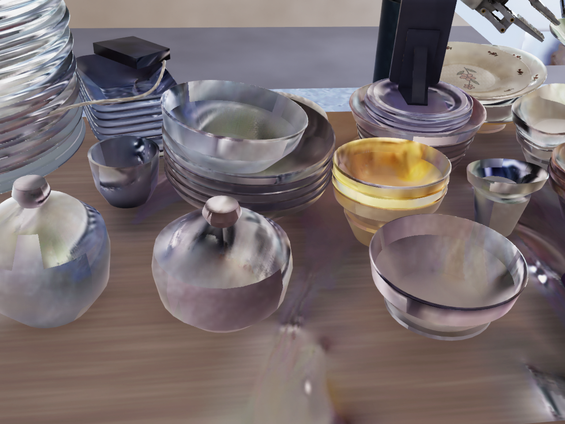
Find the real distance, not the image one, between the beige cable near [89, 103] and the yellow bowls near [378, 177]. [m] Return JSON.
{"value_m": 0.378}
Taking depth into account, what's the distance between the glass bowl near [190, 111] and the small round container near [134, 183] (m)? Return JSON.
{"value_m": 0.113}
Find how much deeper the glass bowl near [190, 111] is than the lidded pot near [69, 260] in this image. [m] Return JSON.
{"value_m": 0.218}
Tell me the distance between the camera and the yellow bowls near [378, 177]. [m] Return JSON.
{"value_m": 0.830}
